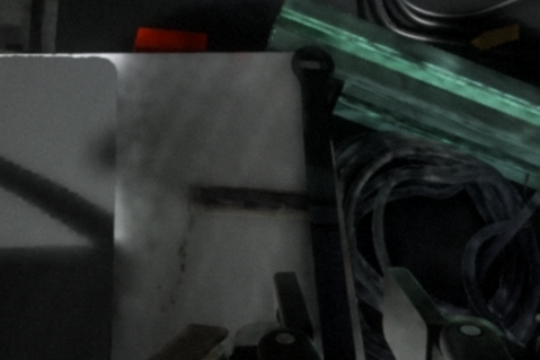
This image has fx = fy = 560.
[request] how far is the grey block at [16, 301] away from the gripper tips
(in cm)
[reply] 10.7
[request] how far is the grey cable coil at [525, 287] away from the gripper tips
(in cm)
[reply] 17.6
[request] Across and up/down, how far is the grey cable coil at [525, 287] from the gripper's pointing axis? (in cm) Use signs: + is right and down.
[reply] [12.2, 5.0]
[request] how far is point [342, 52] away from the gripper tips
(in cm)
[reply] 15.8
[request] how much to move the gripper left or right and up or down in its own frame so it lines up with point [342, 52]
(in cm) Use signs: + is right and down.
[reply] [2.4, -7.0]
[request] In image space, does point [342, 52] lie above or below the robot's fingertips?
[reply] above
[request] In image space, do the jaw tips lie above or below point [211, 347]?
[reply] above
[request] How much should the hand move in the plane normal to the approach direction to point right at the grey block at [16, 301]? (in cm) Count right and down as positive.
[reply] [-10.4, 1.0]
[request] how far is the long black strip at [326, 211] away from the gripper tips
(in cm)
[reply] 7.6
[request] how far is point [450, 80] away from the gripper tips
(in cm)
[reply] 18.4
